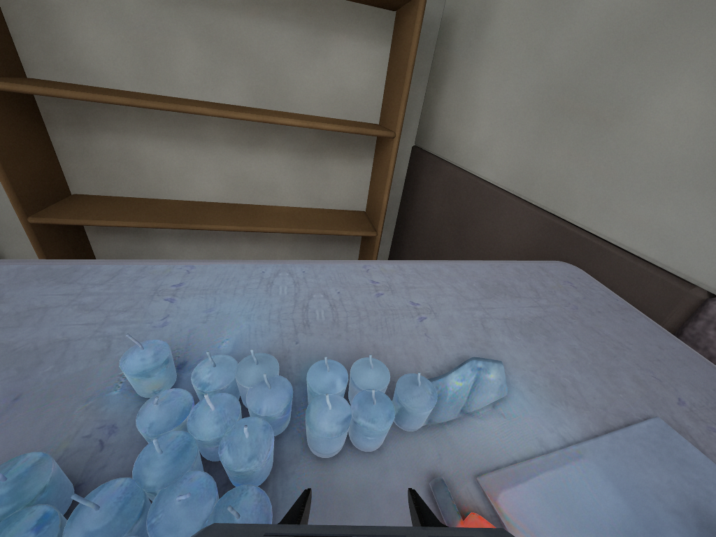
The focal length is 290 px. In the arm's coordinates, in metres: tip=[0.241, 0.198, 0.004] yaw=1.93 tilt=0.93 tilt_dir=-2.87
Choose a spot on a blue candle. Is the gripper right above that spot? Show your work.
Blue candle: at (210, 435)
Going straight down, the gripper lands: below the picture
Offset right in the picture ≈ -0.103 m
Offset up in the picture ≈ 0.049 m
Picture right, in the arm's axes = (cos(yaw), sin(yaw)) = (cos(1.93), sin(1.93)) = (-0.352, 0.936)
Picture up, in the arm's axes = (-sin(yaw), cos(yaw)) = (-0.936, -0.352)
Move = offset right × picture right + offset up × picture up = -0.103 × (-0.352, 0.936) + 0.049 × (-0.936, -0.352) = (-0.010, -0.114) m
New position = tip + move = (0.241, 0.198) + (-0.010, -0.114) = (0.231, 0.084) m
Length of the move = √((-0.010)² + (-0.114)²) = 0.114 m
Lined up (within 0.02 m)? 0.114 ≥ 0.02, so no
